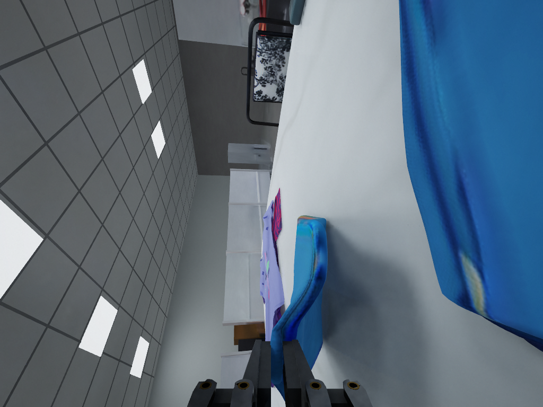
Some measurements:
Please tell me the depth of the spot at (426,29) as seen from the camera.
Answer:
approximately 0.115 meters
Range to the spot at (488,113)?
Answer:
approximately 0.089 meters
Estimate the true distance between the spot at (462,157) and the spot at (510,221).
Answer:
approximately 0.033 meters
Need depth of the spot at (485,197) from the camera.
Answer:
approximately 0.092 meters
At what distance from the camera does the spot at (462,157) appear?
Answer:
approximately 0.100 meters
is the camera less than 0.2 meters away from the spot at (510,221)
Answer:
yes
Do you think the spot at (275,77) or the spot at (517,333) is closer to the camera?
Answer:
the spot at (517,333)
